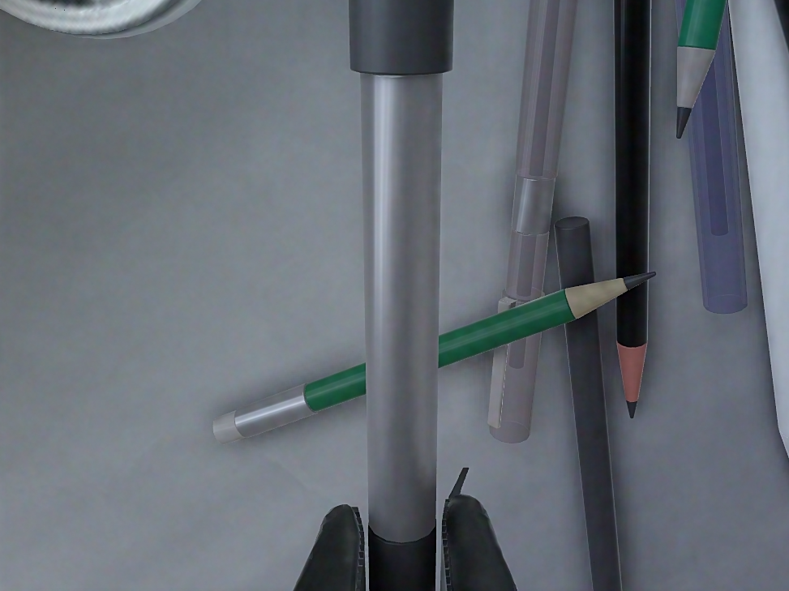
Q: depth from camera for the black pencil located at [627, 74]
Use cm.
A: Around 15.5 cm.
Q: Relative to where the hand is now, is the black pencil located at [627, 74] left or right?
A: Right.
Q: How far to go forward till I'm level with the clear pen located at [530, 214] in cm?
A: Around 7.7 cm.
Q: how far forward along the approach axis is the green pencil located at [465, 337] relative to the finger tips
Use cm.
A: Around 6.7 cm.
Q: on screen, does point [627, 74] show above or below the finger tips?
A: Above.
